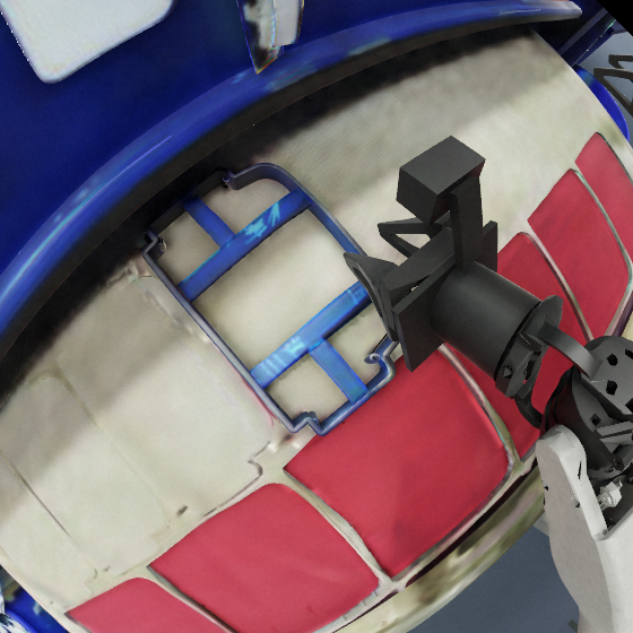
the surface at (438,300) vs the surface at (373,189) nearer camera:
The surface at (438,300)
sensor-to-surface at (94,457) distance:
25.8 centimeters
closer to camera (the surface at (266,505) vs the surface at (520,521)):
The surface at (266,505)
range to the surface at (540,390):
34.4 centimeters
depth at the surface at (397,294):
19.9 centimeters
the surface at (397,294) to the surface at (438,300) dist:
2.5 centimeters
